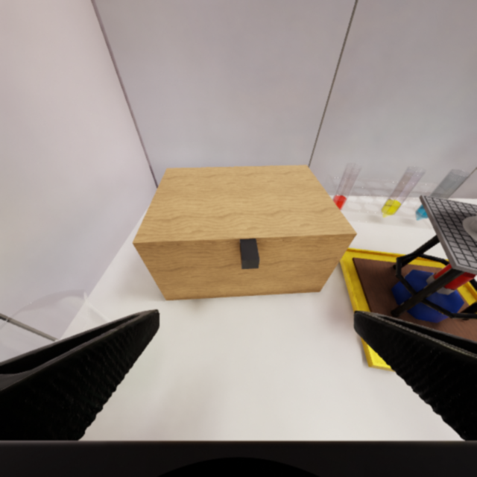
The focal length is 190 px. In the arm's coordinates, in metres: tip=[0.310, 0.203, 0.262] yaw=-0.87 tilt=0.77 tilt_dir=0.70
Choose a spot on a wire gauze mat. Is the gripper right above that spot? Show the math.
Wire gauze mat: at (462, 247)
Where the gripper would land: (243, 381)
Gap right in the picture: about 0.212 m
Gap up in the picture: about 0.088 m
Picture right, in the arm's axes = (cos(yaw), sin(yaw)) = (cos(-0.87), sin(-0.87)) = (0.645, -0.764)
Picture up, in the arm's axes = (-sin(yaw), cos(yaw)) = (0.764, 0.645)
Move = gap right * picture right + gap up * picture up = 0.212 * (0.645, -0.764) + 0.088 * (0.764, 0.645) = (0.204, -0.105) m
New position = tip + move = (0.310, 0.203) + (0.204, -0.105) = (0.514, 0.098) m
Distance to move = sqrt(0.204^2 + (-0.105)^2) = 0.229 m
Lined up (within 0.02 m)? 0.229 >= 0.02, so no
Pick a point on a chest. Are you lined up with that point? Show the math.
Chest: at (290, 218)
Where the gripper would land: (243, 381)
Gap right in the picture: about 0.056 m
Gap up in the picture: about 0.146 m
Picture right, in the arm's axes = (cos(yaw), sin(yaw)) = (cos(-0.87), sin(-0.87)) = (0.645, -0.764)
Picture up, in the arm's axes = (-sin(yaw), cos(yaw)) = (0.764, 0.645)
Move = gap right * picture right + gap up * picture up = 0.056 * (0.645, -0.764) + 0.146 * (0.764, 0.645) = (0.148, 0.051) m
New position = tip + move = (0.310, 0.203) + (0.148, 0.051) = (0.458, 0.254) m
Distance to move = sqrt(0.148^2 + 0.051^2) = 0.157 m
Lined up (within 0.02 m)? 0.157 >= 0.02, so no
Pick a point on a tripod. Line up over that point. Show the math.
Tripod: at (439, 281)
Where the gripper would land: (243, 381)
Gap right in the picture: about 0.224 m
Gap up in the picture: about 0.082 m
Picture right, in the arm's axes = (cos(yaw), sin(yaw)) = (cos(-0.87), sin(-0.87)) = (0.645, -0.764)
Picture up, in the arm's axes = (-sin(yaw), cos(yaw)) = (0.764, 0.645)
Move = gap right * picture right + gap up * picture up = 0.224 * (0.645, -0.764) + 0.082 * (0.764, 0.645) = (0.207, -0.118) m
New position = tip + move = (0.310, 0.203) + (0.207, -0.118) = (0.517, 0.085) m
Distance to move = sqrt(0.207^2 + (-0.118)^2) = 0.238 m
Lined up already (within 0.02 m)? 0.238 >= 0.02, so no
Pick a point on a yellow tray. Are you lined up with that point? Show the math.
Yellow tray: at (358, 297)
Where the gripper would land: (243, 381)
Gap right in the picture: about 0.183 m
Gap up in the picture: about 0.107 m
Picture right, in the arm's axes = (cos(yaw), sin(yaw)) = (cos(-0.87), sin(-0.87)) = (0.645, -0.764)
Picture up, in the arm's axes = (-sin(yaw), cos(yaw)) = (0.764, 0.645)
Move = gap right * picture right + gap up * picture up = 0.183 * (0.645, -0.764) + 0.107 * (0.764, 0.645) = (0.200, -0.071) m
New position = tip + move = (0.310, 0.203) + (0.200, -0.071) = (0.510, 0.132) m
Distance to move = sqrt(0.200^2 + (-0.071)^2) = 0.212 m
Lined up (within 0.02 m)? 0.212 >= 0.02, so no
